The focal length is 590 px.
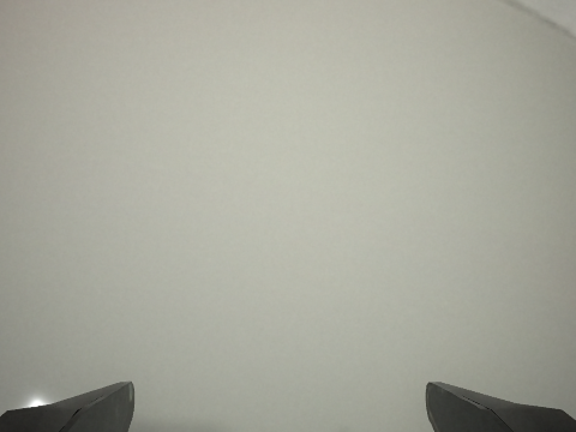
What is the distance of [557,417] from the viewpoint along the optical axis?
0.304ft

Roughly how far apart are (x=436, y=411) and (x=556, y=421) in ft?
0.111

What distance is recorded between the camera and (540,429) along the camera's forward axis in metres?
0.088

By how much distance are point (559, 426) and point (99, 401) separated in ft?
0.241

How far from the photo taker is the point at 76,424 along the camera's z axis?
0.088 meters

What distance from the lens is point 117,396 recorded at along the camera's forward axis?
0.112 meters

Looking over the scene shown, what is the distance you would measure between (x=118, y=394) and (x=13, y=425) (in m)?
0.028

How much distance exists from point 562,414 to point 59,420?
0.077 meters

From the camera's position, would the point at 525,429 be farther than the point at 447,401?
No

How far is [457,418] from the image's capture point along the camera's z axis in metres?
0.108

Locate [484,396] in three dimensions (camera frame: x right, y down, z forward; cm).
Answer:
(3.5, 3.3, 10.8)

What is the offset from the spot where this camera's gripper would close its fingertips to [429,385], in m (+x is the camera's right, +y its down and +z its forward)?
(0.032, -0.003, -0.003)

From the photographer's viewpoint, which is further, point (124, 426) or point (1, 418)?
point (124, 426)

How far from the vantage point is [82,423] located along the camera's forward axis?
0.298 feet

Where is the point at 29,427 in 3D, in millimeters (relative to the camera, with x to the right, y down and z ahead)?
(-38, 31, 86)

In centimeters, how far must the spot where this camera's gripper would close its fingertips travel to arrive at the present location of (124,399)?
3.4

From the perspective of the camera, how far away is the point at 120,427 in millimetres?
115

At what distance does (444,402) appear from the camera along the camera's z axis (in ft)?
0.382

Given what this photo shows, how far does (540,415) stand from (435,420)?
0.108 feet

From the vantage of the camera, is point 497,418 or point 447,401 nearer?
point 497,418

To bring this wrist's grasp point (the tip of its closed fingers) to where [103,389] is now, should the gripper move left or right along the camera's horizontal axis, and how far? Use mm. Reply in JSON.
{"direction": "left", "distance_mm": 34}

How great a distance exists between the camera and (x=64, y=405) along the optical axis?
97mm

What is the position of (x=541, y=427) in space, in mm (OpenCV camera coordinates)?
(37, 31, 89)

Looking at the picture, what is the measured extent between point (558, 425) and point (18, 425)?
0.263ft
